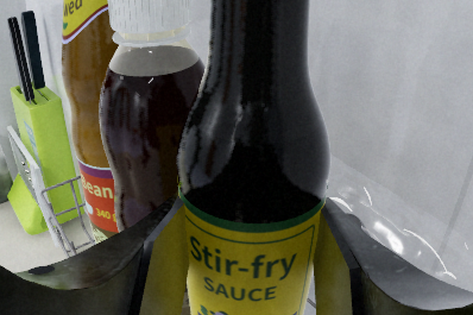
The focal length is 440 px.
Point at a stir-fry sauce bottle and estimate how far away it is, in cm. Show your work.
Location: (241, 228)
Endpoints: (178, 190), (325, 197)
Apparent size = √((325 - 178)² + (197 - 190)²) = 147 px
Actual size ≈ 4.3 cm
Depth = focal length · actual size / apparent size = 440 · 4.3 / 147 = 12.9 cm
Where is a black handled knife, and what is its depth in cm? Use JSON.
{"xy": [18, 41], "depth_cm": 55.0}
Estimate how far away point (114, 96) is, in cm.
15.8
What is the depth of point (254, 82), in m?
0.105
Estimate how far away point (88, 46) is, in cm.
19.8
